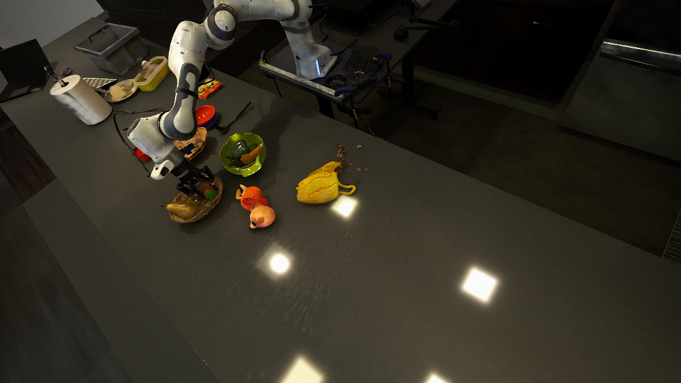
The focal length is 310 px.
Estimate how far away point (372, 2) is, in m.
1.59
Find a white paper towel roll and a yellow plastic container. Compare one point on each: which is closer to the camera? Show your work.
White paper towel roll: pixel (77, 94), depth ≈ 155.7 cm
Yellow plastic container: pixel (145, 86), depth ≈ 174.6 cm
Compare the depths: 155.7 < 174.6
Answer: white paper towel roll
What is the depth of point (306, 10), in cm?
119.4
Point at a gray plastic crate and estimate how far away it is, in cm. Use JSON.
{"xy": [110, 40], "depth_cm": 207.2}
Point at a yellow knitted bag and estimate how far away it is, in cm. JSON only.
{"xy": [320, 192], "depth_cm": 108.1}
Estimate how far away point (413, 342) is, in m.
0.82
